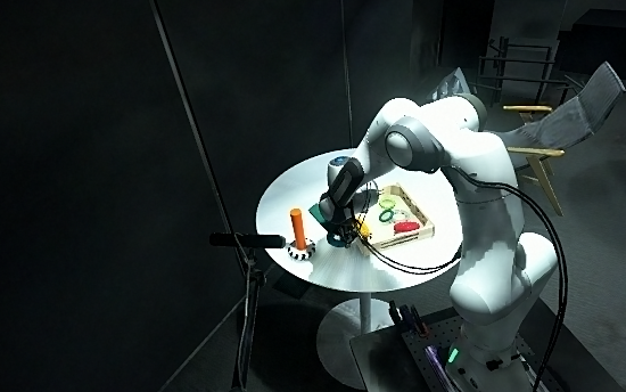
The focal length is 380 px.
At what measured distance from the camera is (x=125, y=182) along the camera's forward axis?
5.344ft

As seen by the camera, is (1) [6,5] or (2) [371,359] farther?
(1) [6,5]

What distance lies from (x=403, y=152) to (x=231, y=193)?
165.4 cm

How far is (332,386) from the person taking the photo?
6.778ft

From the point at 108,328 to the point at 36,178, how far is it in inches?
31.11

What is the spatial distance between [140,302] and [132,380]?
443 mm

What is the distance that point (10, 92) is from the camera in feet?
3.966

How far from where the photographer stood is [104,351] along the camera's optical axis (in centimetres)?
175.4

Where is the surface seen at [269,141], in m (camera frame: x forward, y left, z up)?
(2.402, 0.275, 0.339)

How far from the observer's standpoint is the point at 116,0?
141.1 cm

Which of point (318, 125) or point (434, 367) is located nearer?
point (434, 367)

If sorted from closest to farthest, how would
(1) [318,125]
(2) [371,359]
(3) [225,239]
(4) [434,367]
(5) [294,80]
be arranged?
(3) [225,239] < (4) [434,367] < (2) [371,359] < (5) [294,80] < (1) [318,125]

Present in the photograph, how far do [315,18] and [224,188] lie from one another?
1252 millimetres

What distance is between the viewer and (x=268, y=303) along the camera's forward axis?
2545mm

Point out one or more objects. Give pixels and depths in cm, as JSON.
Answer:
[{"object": "toy", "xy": [299, 252], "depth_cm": 138.2}]

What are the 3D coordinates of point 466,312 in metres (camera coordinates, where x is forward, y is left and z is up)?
(0.718, -0.288, -0.220)

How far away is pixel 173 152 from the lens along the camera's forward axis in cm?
179.9

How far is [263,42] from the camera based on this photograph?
212.8cm
